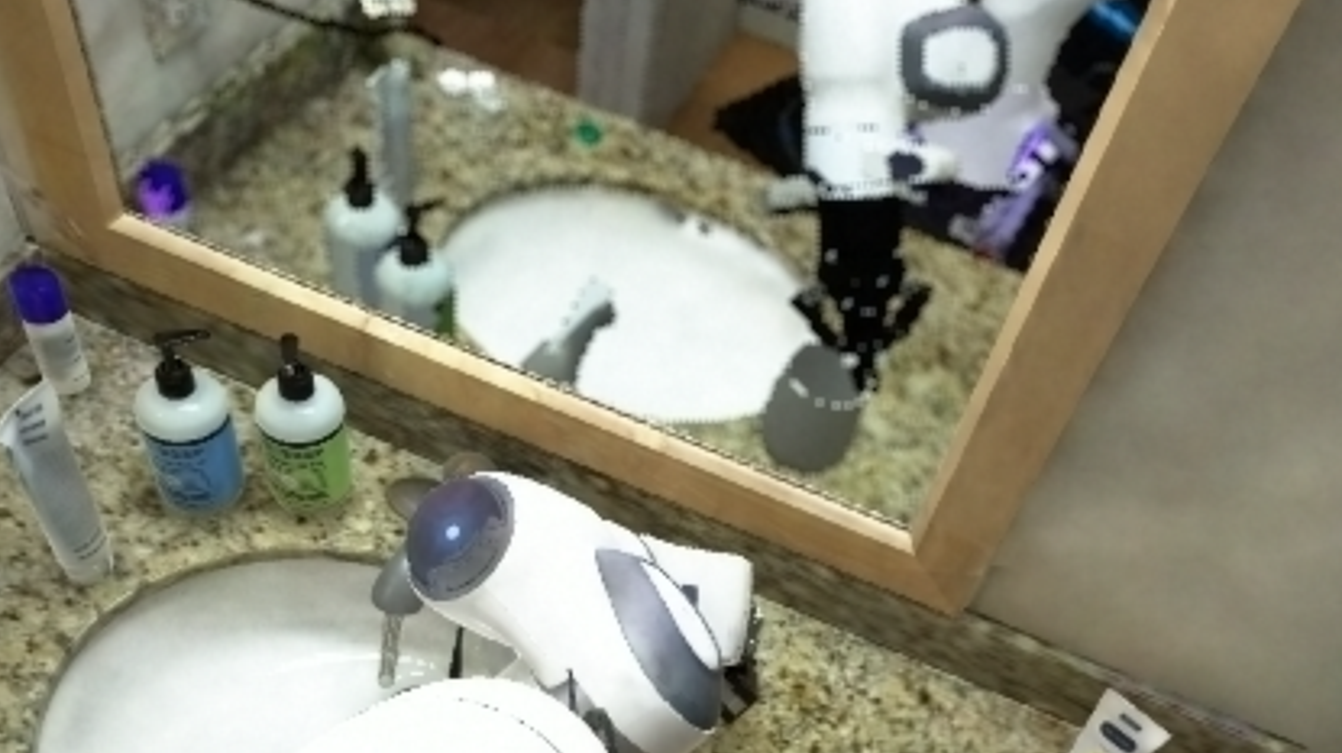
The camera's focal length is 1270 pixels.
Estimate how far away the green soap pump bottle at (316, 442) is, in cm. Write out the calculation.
Real size ≈ 6.7 cm
Edge pixels: (262, 450), (348, 439)
Size in the image = √((348 − 262)² + (450 − 439)²) = 87 px
Depth = focal length × real size ÷ size in the image = 1270 × 6.7 ÷ 87 = 97.8 cm
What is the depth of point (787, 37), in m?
0.745
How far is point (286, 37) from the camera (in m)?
0.869
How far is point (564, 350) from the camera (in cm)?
100.4
